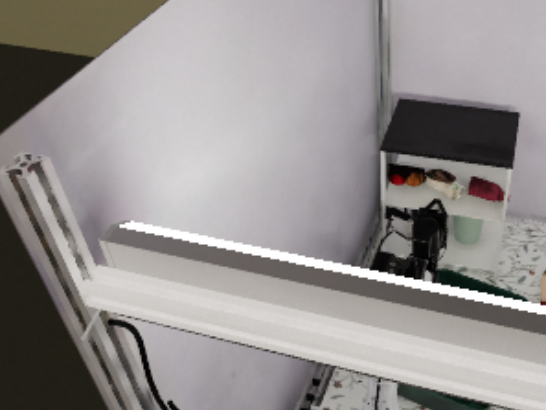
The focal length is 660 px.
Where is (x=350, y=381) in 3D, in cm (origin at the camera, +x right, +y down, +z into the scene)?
(17.0, 37.6, 145.4)

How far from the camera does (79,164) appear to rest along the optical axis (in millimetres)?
701

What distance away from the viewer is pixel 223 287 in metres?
0.655

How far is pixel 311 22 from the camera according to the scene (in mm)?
1162

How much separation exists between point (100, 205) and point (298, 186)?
0.569 metres

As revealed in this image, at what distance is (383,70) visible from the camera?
1589 mm

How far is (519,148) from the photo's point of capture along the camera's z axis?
160.8cm

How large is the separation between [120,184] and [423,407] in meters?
0.895

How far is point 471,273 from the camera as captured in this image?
1613mm

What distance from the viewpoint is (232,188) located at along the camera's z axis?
1.014m

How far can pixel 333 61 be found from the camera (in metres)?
1.306

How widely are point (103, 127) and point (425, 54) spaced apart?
40.00 inches

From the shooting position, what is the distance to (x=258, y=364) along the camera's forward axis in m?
1.255

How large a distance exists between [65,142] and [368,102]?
3.384 ft

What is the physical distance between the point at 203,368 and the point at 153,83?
469mm

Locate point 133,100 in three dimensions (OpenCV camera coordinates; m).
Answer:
(-0.149, -0.117, 0.753)

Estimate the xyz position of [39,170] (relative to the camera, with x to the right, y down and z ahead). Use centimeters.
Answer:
(-19.8, -3.3, 61.9)

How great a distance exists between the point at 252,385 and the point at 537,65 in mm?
926
